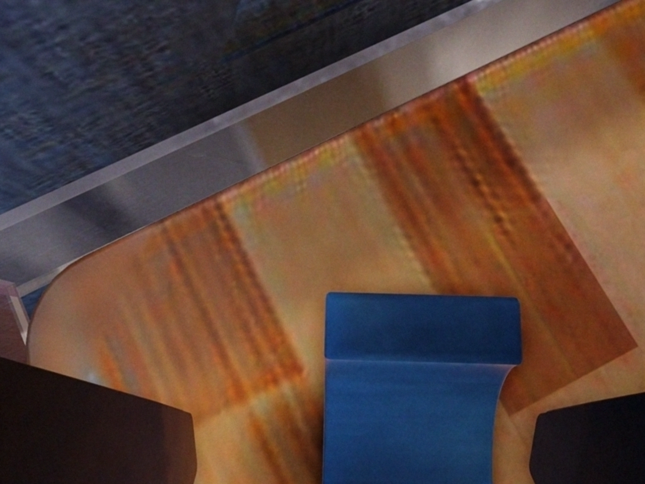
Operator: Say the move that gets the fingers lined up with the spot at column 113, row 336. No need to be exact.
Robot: Left 2 inches / up 0 inches
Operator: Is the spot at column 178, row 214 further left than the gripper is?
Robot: Yes
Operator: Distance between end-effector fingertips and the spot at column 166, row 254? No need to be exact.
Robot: 2 inches
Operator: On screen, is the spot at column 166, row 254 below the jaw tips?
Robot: No
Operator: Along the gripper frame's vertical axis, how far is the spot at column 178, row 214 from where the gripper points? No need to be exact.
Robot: Up 1 inch
